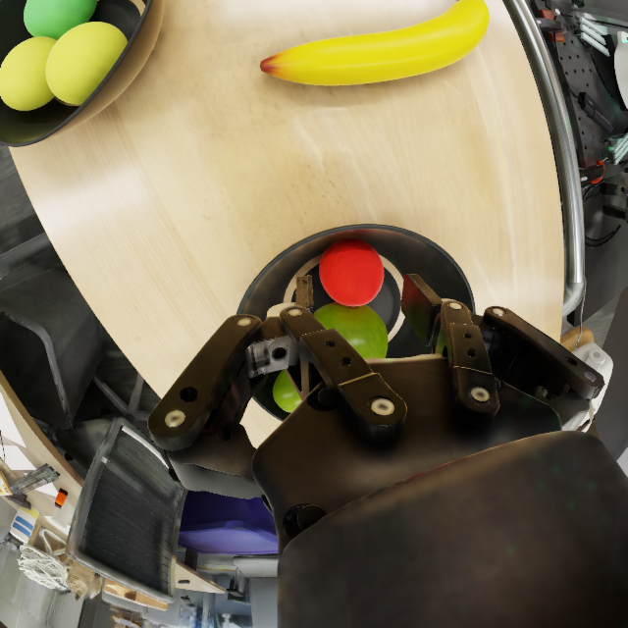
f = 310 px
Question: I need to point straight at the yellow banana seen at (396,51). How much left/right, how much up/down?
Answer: right: 31 mm; up: 143 mm

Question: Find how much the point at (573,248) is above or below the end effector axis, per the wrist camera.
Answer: up: 7 mm

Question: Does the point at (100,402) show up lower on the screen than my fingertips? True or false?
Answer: true

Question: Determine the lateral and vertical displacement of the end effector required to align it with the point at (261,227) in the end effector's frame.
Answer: left: 56 mm; up: 19 mm

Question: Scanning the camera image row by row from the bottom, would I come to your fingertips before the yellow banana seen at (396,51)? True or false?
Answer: true

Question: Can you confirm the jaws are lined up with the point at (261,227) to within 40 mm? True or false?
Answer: false

